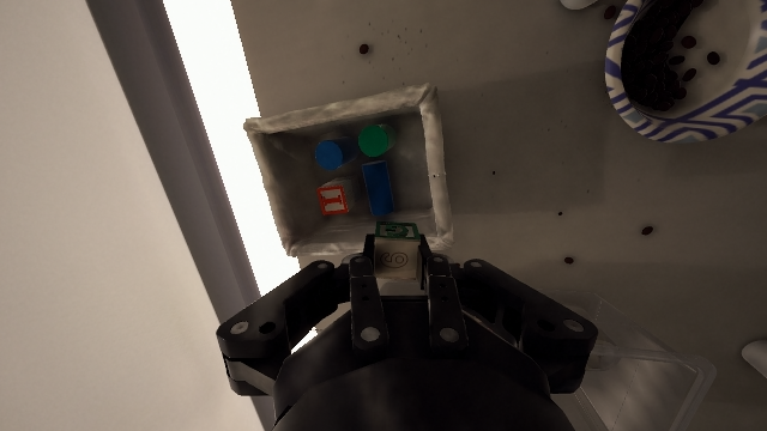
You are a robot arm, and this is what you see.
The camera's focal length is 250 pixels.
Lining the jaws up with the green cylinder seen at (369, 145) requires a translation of 0.8 inches to the left and 2.6 inches up.
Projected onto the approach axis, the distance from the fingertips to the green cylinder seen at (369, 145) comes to 3.2 inches.
